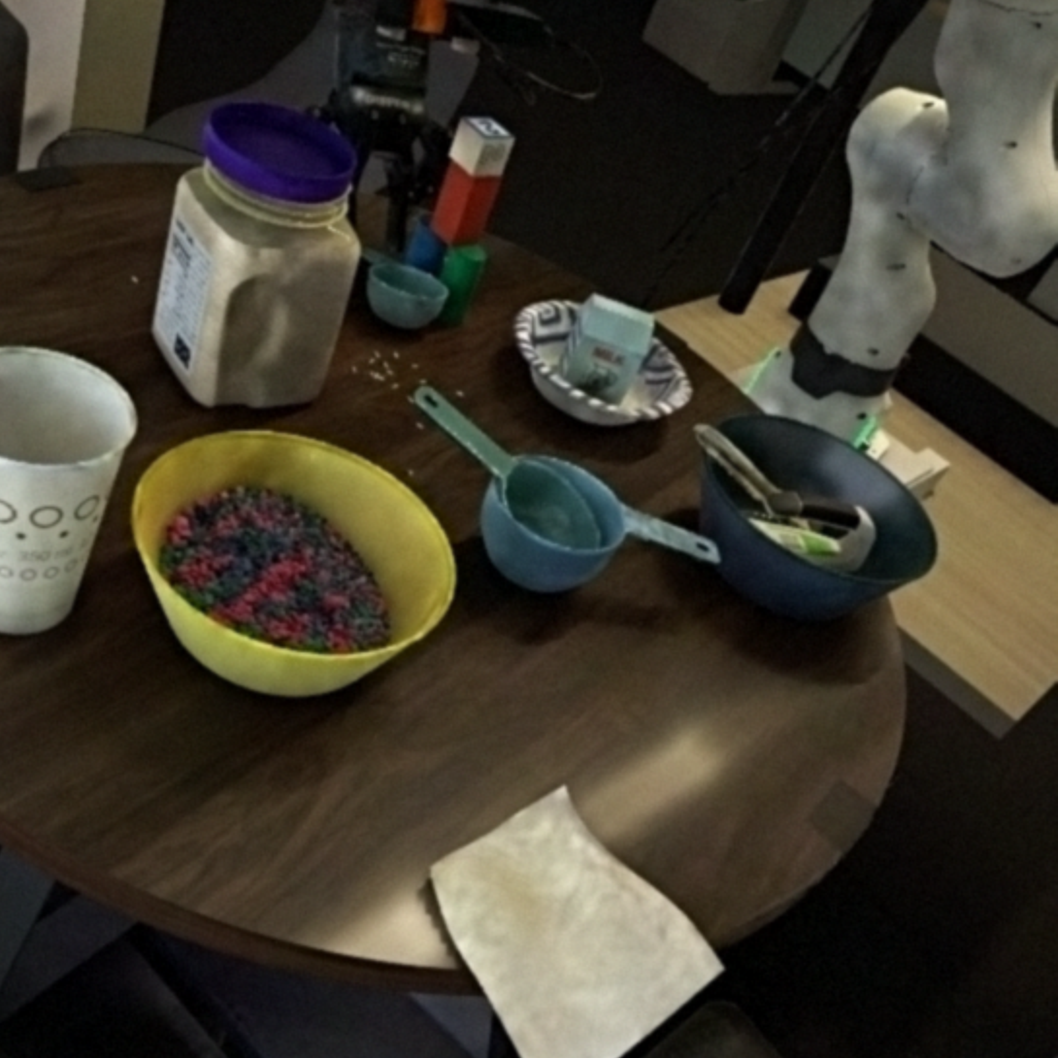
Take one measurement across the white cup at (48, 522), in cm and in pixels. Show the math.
Real size ≈ 13.8 cm
Opposite edges: (25, 347), (61, 621)
Size in pixels = √((61 − 25)² + (621 − 347)²) = 276 px
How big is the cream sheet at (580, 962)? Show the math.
Real size ≈ 12.0 cm
Opposite edges: (485, 836), (638, 1040)
Size in pixels = √((638 − 485)² + (1040 − 836)²) = 255 px
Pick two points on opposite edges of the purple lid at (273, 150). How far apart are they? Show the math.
Real size ≈ 8.8 cm
Opposite edges: (206, 128), (351, 176)
Size in pixels = √((351 − 206)² + (176 − 128)²) = 153 px
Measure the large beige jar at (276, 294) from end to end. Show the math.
Real size ≈ 12.4 cm
Opposite edges: (161, 273), (345, 308)
Size in pixels = √((345 − 161)² + (308 − 273)²) = 187 px
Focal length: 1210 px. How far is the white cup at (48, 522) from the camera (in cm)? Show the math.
Distance from the camera = focal length × real size / size in pixels = 1210 × 13.8 / 276 = 60.5 cm
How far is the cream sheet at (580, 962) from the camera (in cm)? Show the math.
Distance from the camera = focal length × real size / size in pixels = 1210 × 12.0 / 255 = 56.9 cm
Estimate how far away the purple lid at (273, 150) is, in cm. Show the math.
Distance from the camera = focal length × real size / size in pixels = 1210 × 8.8 / 153 = 69.6 cm
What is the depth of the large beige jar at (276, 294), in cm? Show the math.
Distance from the camera = focal length × real size / size in pixels = 1210 × 12.4 / 187 = 80.2 cm
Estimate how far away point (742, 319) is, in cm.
177.2
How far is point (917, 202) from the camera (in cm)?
121.0
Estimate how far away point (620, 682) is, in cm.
73.4
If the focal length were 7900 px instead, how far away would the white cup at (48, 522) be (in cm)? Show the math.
Distance from the camera = focal length × real size / size in pixels = 7900 × 13.8 / 276 = 395.0 cm
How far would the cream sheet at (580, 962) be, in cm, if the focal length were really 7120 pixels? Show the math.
Distance from the camera = focal length × real size / size in pixels = 7120 × 12.0 / 255 = 335.1 cm
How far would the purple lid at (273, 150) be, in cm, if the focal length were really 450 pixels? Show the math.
Distance from the camera = focal length × real size / size in pixels = 450 × 8.8 / 153 = 25.9 cm
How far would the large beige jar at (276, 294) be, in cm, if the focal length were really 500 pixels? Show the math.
Distance from the camera = focal length × real size / size in pixels = 500 × 12.4 / 187 = 33.2 cm
